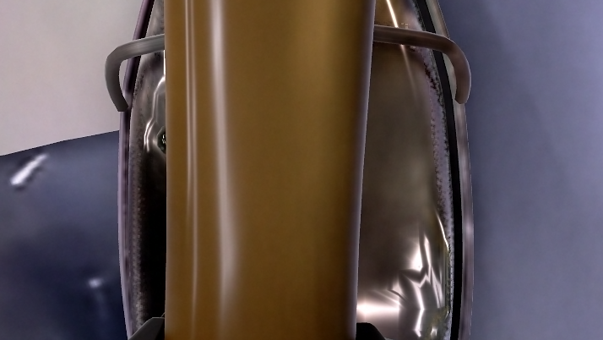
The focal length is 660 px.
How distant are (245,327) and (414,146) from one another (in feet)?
0.298

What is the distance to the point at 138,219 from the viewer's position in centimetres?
17.6

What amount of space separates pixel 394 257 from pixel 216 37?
0.102 m

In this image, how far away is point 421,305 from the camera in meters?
0.172

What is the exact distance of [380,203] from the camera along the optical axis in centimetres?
16.8

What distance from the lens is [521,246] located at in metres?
0.233

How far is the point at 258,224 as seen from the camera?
8.6 centimetres

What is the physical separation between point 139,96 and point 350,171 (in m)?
0.101

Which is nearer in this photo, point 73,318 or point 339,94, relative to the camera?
point 339,94

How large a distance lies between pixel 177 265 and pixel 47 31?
171 mm

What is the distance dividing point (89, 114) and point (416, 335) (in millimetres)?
139

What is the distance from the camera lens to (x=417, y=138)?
0.167m

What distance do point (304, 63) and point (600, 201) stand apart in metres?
0.180

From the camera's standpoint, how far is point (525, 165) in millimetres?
227

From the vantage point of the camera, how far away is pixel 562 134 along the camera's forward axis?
224 mm

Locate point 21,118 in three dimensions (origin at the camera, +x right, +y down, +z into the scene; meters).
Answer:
(-0.102, -0.019, 0.239)

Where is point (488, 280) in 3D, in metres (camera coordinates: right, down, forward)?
(0.067, 0.040, 0.236)

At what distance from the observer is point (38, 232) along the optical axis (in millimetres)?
250

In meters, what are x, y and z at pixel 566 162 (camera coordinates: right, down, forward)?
(0.091, -0.002, 0.226)

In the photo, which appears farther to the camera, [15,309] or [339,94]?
[15,309]
